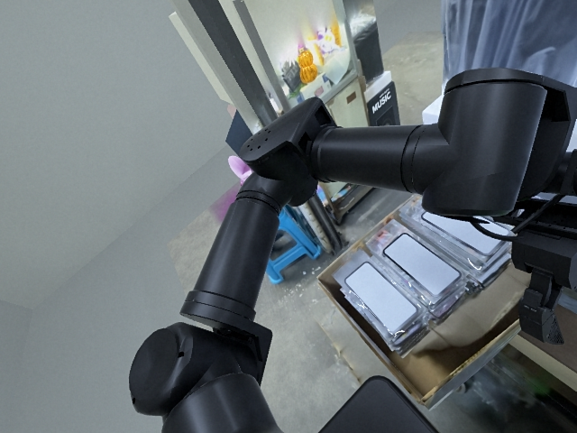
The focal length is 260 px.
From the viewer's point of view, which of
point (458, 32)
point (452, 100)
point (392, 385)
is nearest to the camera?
point (452, 100)

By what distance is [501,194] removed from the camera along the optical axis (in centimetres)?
22.1

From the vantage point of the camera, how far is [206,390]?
24.2 centimetres

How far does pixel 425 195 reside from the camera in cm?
26.5

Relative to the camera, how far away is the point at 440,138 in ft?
0.802

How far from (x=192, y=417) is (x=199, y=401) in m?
0.012

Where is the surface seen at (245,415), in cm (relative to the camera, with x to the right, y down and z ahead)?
(-3.8, 17.5, 23.1)

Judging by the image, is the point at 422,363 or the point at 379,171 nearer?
the point at 379,171

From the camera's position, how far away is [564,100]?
22.1 cm

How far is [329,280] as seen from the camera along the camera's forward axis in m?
0.668

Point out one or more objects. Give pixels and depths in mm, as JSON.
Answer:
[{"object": "packaged phone case", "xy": [395, 243], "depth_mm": 641}, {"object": "white phone case packet", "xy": [402, 308], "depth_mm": 548}]

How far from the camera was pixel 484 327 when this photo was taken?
61.8 cm

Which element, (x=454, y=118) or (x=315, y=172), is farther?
(x=315, y=172)

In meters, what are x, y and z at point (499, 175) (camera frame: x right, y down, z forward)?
(0.176, -0.034, 0.218)

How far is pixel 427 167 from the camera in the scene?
0.823 feet

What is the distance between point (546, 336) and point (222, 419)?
0.390 metres

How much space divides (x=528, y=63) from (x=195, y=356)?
603 millimetres

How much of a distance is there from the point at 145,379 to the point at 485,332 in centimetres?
70.6
